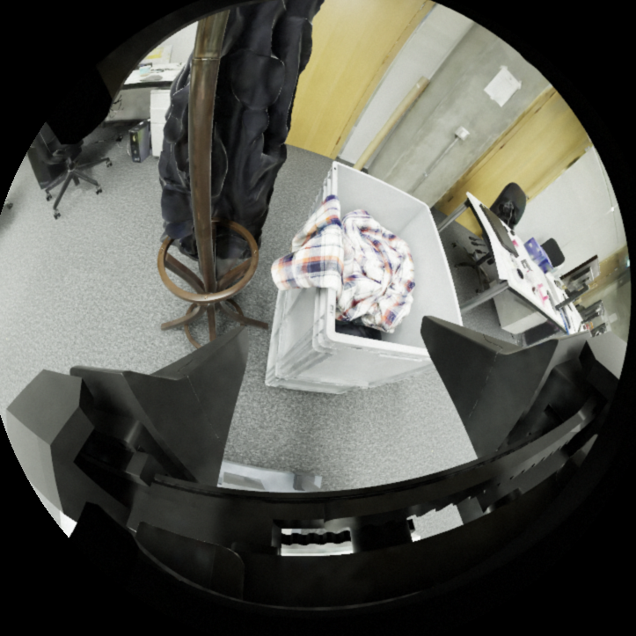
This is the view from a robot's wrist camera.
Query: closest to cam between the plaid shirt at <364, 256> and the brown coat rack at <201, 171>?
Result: brown coat rack
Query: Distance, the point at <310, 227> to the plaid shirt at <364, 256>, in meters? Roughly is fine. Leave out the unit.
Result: 0.21
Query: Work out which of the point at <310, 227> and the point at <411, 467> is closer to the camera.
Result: point at <310, 227>
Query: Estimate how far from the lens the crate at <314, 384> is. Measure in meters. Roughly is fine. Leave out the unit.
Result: 0.94
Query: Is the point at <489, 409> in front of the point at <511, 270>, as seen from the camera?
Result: Yes
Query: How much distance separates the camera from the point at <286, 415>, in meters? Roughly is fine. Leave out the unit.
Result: 1.00
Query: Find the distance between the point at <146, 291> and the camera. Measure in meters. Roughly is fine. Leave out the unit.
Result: 0.96
